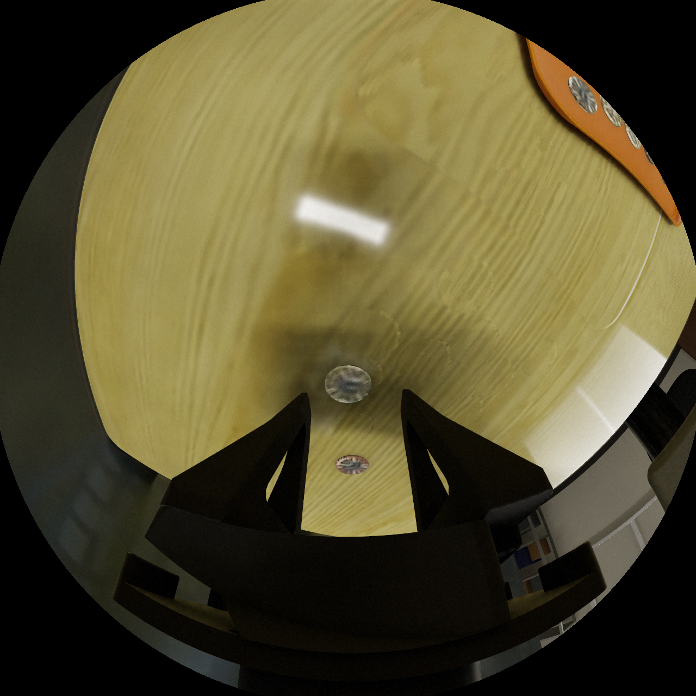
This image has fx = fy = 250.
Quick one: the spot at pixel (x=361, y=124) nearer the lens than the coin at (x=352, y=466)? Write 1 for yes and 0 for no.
1
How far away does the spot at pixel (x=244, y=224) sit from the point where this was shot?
3.6 inches
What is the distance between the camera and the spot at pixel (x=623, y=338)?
4.4 inches
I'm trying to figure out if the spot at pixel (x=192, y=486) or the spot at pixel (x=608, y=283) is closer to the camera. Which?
The spot at pixel (x=192, y=486)
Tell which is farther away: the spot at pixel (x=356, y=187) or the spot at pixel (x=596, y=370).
The spot at pixel (x=596, y=370)
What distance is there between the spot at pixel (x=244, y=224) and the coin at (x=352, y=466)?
6.7 inches
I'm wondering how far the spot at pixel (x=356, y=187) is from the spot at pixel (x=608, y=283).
6.8 inches
